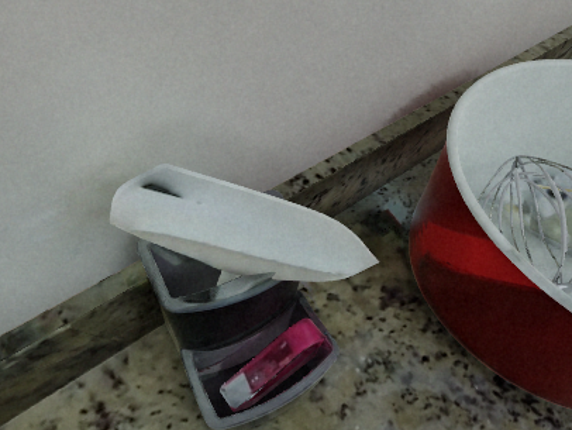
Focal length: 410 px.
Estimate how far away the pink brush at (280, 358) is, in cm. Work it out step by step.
Physical span ≈ 7.8 cm
Opposite edges: (227, 401), (318, 328)
Apparent span = √((318 − 227)² + (401 − 328)²) = 117 px
Depth = focal length × physical span ÷ apparent span = 410 × 7.8 ÷ 117 = 27.3 cm
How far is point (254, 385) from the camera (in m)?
0.272
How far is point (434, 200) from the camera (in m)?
0.341
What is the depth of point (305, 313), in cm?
30.0
